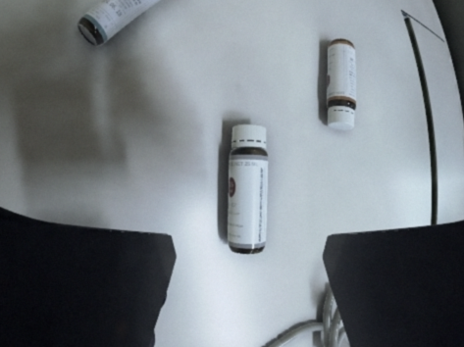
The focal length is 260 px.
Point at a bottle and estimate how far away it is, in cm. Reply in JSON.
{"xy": [251, 224], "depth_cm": 14.9}
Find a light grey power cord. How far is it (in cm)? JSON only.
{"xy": [331, 340], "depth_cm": 19.3}
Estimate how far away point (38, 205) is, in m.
0.119
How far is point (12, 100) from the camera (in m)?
0.104
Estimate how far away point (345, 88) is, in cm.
17.4
